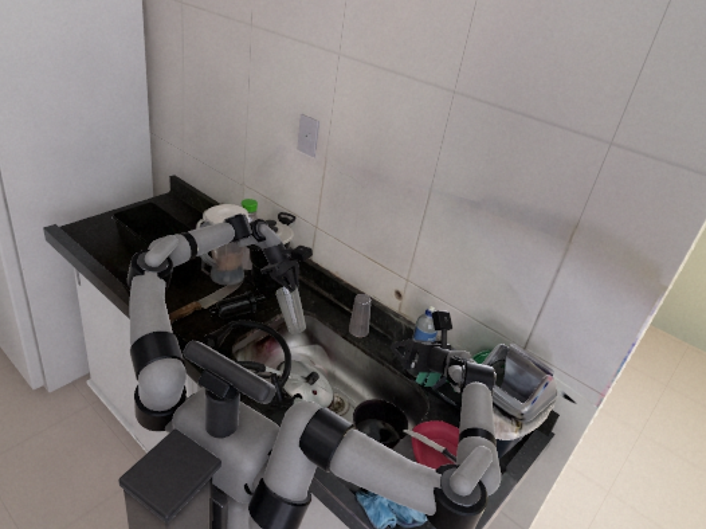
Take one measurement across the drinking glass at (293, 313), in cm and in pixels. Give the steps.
Physical size: about 12.8 cm
Endpoints: (285, 287), (300, 332)
Apparent size = sqrt((300 - 285)^2 + (332 - 287)^2) = 47 px
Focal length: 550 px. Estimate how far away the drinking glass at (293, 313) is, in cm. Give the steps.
Depth = focal length * physical size / apparent size = 550 * 12.8 / 47 = 149.8 cm
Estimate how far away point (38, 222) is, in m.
2.094
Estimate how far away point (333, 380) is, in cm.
173.9
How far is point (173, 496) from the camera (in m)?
0.860
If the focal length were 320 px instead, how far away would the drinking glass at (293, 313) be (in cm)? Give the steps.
Depth = focal length * physical size / apparent size = 320 * 12.8 / 47 = 87.1 cm
